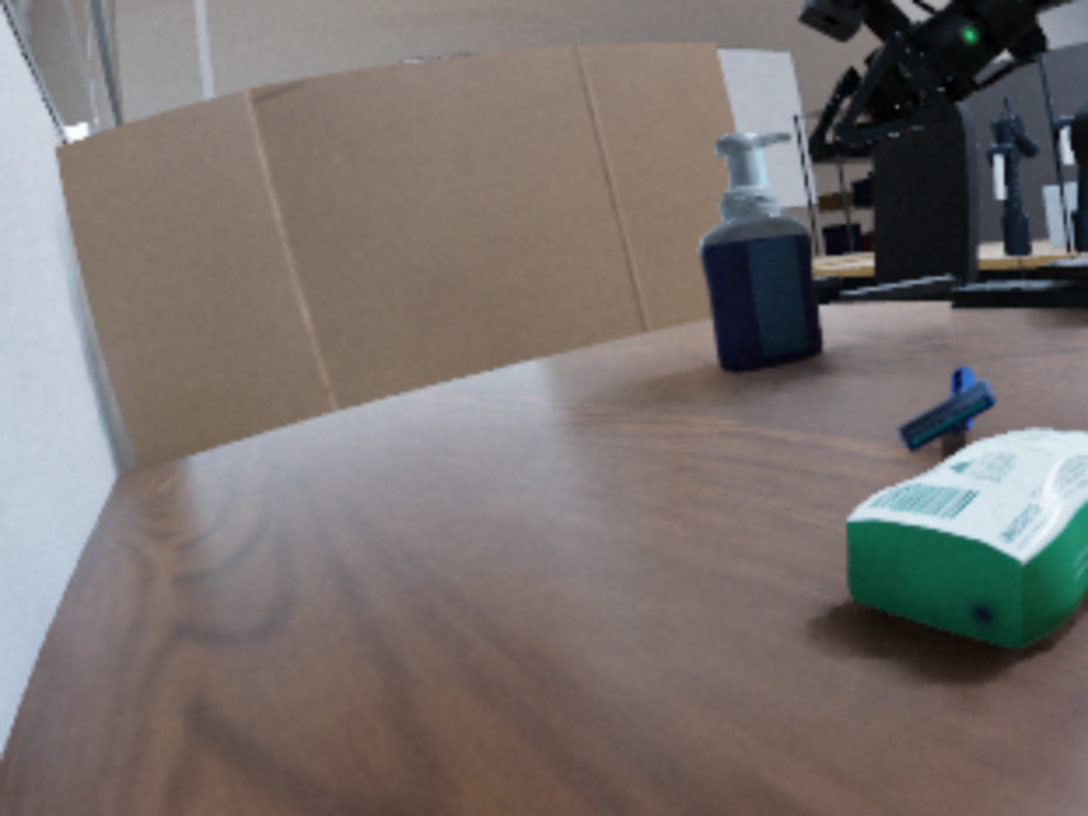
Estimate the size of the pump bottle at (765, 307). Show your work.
Real size ~ 10.7 cm
Endpoints: (750, 217), (775, 367)
Apparent size = sqrt((775 - 750)**2 + (367 - 217)**2) = 152 px
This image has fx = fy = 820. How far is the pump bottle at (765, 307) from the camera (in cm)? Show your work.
Depth = focal length * real size / apparent size = 820 * 10.7 / 152 = 57.7 cm
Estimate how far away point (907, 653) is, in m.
0.176
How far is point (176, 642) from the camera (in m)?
0.249
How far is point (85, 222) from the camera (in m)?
0.596
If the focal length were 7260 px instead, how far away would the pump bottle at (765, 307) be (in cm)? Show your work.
Depth = focal length * real size / apparent size = 7260 * 10.7 / 152 = 511.1 cm
